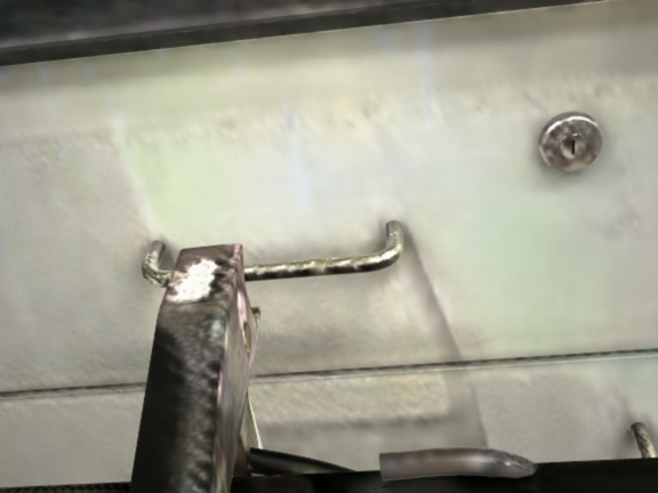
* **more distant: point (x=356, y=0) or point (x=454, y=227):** point (x=454, y=227)
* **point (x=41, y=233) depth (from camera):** 36.0 cm
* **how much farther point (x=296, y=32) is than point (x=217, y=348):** 12.9 cm
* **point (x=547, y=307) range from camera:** 37.2 cm
